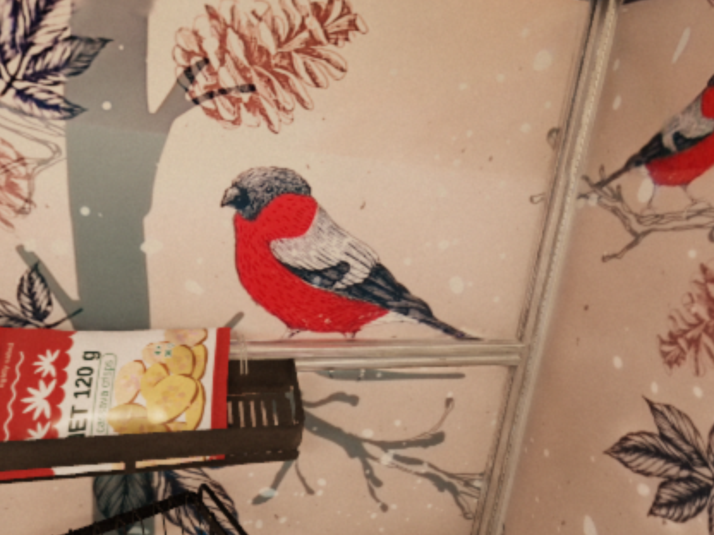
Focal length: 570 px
Of the surface at x=524, y=314 and the black wall shelf basket seen at x=227, y=444, the more remote from the camera is the surface at x=524, y=314.
Looking through the camera, the surface at x=464, y=203 is about 85.1cm away.
The surface at x=464, y=203 and the black wall shelf basket seen at x=227, y=444 are 47.2cm apart.
Measured point to point, the surface at x=244, y=156 and the surface at x=428, y=486 are 64.0cm apart.
The camera is separated from the surface at x=465, y=436 by 97.8cm.
The additional distance from the camera to the surface at x=428, y=486, beyond the surface at x=568, y=83, is 15.7cm.
